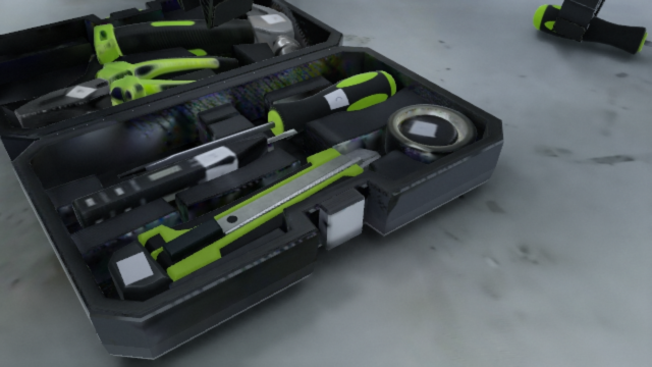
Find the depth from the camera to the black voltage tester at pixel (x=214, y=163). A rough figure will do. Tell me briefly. It's about 31 centimetres away.
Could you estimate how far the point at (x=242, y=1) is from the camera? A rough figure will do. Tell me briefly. About 30 centimetres from the camera.
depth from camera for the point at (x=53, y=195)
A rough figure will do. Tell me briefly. Looks like 29 centimetres.
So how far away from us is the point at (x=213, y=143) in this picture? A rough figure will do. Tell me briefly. Its depth is about 34 centimetres.
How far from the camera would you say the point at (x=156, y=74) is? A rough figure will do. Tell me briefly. Around 41 centimetres.
